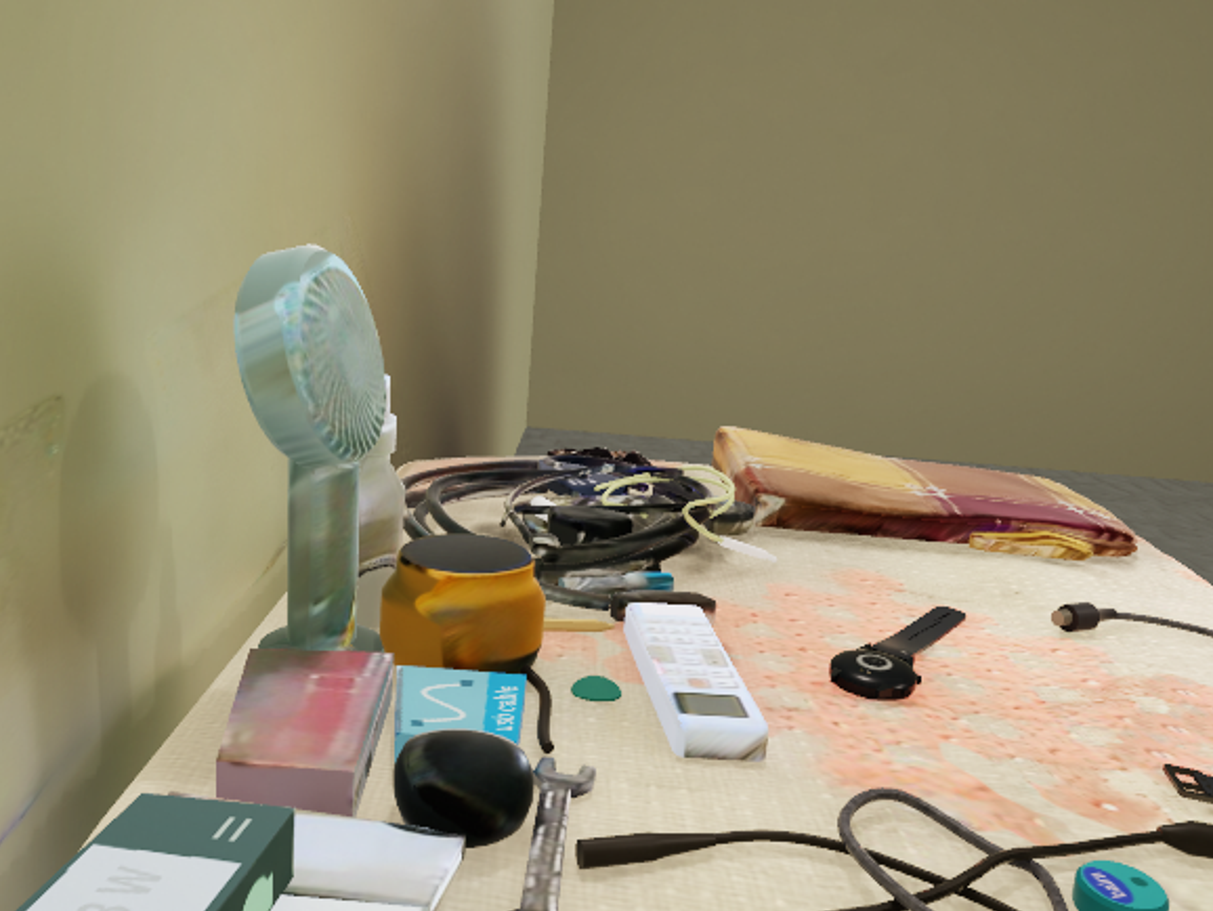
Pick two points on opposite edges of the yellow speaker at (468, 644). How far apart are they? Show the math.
True size ≈ 7.8 cm
Edges: (384, 648), (541, 641)
Apparent size = √((541 − 384)² + (648 − 641)²) = 157 px
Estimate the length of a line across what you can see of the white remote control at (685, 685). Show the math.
True size ≈ 4.6 cm
Edges: (650, 701), (734, 665)
Apparent size = √((734 − 650)² + (701 − 665)²) = 91 px
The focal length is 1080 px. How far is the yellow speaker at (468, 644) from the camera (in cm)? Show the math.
Distance from the camera = focal length × true size / apparent size = 1080 × 7.8 / 157 = 53.7 cm
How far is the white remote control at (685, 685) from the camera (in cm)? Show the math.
Distance from the camera = focal length × true size / apparent size = 1080 × 4.6 / 91 = 54.6 cm
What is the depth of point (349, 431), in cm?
50.1
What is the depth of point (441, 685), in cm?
49.5
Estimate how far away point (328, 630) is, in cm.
53.0
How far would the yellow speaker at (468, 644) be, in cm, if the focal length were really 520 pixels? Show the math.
Distance from the camera = focal length × true size / apparent size = 520 × 7.8 / 157 = 25.8 cm
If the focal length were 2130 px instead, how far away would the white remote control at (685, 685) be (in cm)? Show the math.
Distance from the camera = focal length × true size / apparent size = 2130 × 4.6 / 91 = 107.7 cm
